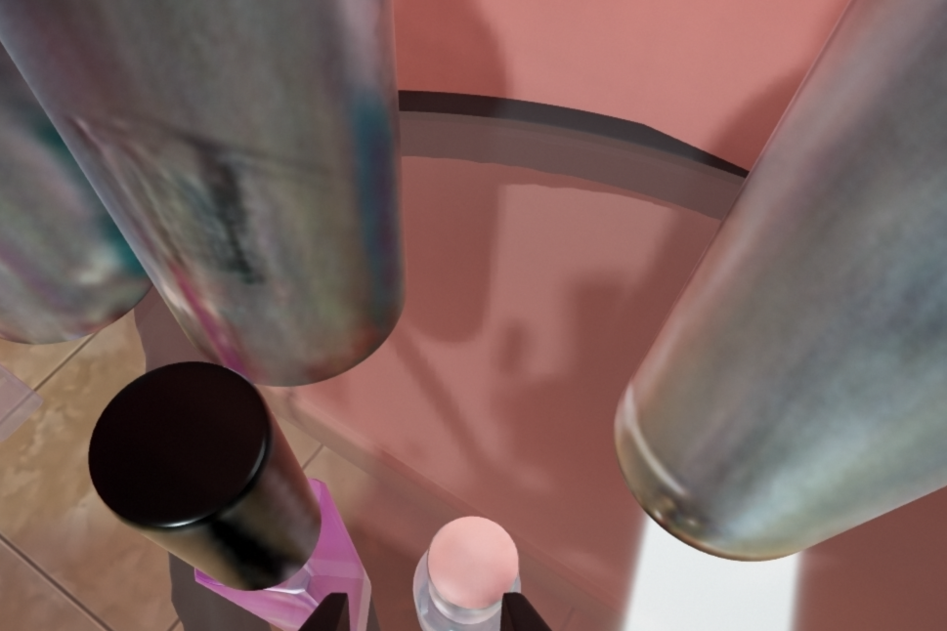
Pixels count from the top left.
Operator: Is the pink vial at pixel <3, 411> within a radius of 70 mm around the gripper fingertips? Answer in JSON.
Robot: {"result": false}
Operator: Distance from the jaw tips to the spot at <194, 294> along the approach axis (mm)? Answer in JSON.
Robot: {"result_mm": 75}
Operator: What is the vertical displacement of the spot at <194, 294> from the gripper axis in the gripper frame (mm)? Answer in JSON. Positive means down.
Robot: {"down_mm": -31}
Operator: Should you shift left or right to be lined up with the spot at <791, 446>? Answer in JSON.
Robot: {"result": "right"}
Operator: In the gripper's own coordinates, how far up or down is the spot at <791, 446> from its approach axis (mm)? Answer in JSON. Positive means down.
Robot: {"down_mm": -19}
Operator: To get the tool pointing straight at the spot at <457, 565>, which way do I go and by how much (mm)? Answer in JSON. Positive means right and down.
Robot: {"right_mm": 6, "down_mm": 0}
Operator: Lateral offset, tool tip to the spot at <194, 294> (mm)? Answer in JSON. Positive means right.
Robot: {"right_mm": -55}
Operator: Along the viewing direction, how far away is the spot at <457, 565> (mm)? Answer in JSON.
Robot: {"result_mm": 119}
